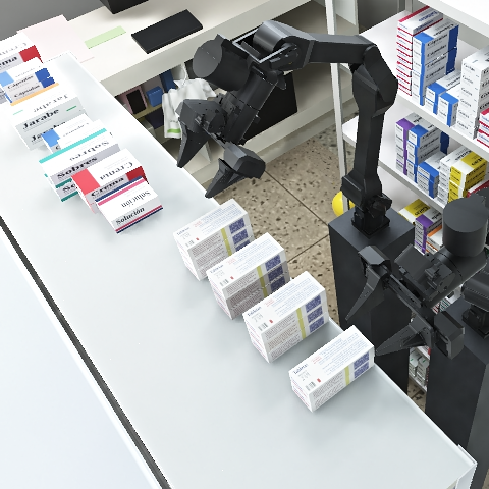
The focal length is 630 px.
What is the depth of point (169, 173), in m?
1.146
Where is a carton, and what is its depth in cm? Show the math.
Pixel: (343, 354)
Edge pixels: (297, 389), (365, 338)
Size in the image = sqrt((365 - 297)^2 + (389 - 338)^2) = 85 px
Physical size: about 11.1 cm
Distance from the camera = focal length * physical size / size in the image = 630 * 11.1 / 85 = 82.3 cm
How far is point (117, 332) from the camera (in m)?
0.936
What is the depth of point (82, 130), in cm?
117.9
